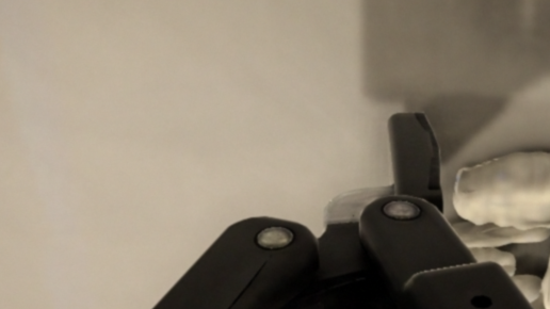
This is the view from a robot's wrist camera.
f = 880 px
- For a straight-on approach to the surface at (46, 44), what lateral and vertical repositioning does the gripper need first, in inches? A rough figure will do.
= left: 4; up: 1
